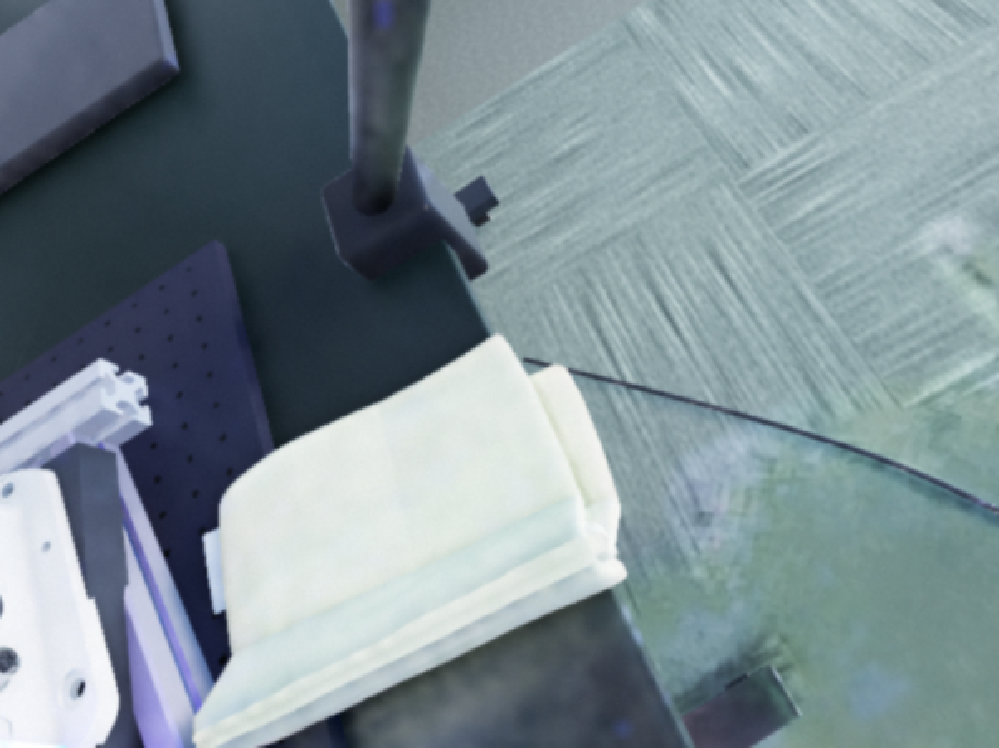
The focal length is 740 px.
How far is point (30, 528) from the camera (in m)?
0.391
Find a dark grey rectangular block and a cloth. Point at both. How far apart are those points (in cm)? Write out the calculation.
Dark grey rectangular block: at (130, 57), depth ≈ 71.2 cm
Cloth: at (357, 601), depth ≈ 35.9 cm
Gap across the image ≈ 47.7 cm
Depth gap = 71.2 − 35.9 = 35.3 cm
Straight-line distance = √(gap across the image² + depth gap²) = √(47.7² + 35.3²) = 59.3 cm
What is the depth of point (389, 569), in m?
0.369
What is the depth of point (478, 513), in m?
0.371
